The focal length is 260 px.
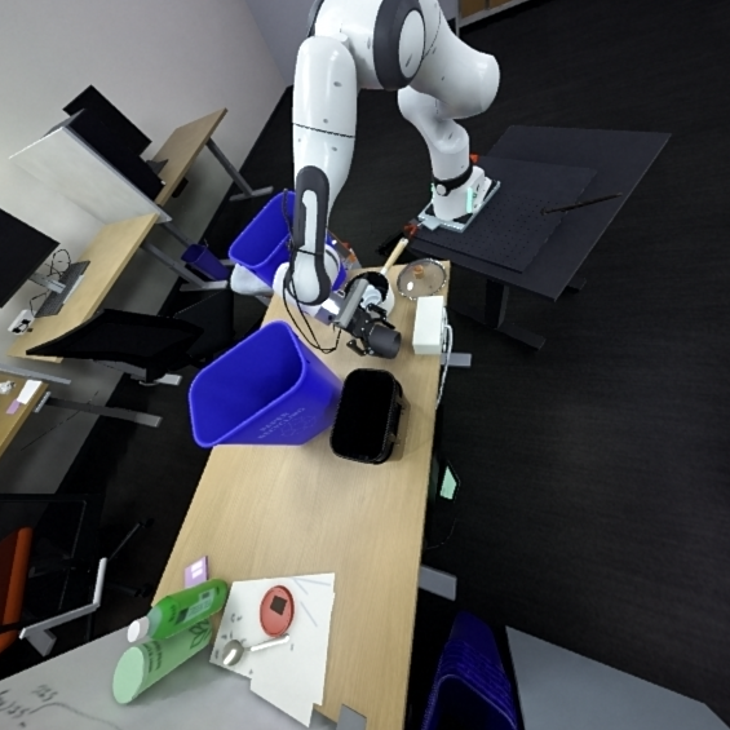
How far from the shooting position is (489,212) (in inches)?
34.61

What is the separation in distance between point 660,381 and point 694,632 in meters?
0.873

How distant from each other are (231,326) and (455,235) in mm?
1392

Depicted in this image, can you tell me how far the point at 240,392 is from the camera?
0.741 metres

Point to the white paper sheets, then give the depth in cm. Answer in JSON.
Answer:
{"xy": [300, 672], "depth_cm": 61.8}

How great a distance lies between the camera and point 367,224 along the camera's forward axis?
2.193 metres

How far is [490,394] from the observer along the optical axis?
135.5 cm

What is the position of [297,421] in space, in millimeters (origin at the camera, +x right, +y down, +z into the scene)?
(-163, 136, 664)

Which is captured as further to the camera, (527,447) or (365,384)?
(527,447)

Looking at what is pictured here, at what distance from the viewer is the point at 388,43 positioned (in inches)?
14.34

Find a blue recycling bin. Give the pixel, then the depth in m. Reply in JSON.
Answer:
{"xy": [268, 398], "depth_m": 0.817}

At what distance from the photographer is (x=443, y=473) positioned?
125.2 centimetres

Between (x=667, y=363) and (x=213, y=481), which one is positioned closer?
(x=213, y=481)

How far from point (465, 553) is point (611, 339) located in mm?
1224

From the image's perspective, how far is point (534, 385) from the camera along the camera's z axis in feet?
4.244

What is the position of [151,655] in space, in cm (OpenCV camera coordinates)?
(-44.1, 60.2, 59.8)

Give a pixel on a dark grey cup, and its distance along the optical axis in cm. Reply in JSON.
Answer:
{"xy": [384, 337], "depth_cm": 74.8}

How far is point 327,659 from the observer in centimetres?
60.9

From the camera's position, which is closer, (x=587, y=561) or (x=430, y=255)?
(x=430, y=255)

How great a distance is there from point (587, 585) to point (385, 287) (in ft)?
4.405

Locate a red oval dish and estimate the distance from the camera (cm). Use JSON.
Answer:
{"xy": [279, 598], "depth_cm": 67.6}

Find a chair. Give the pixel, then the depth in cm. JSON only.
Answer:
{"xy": [1, 602], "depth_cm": 123.0}
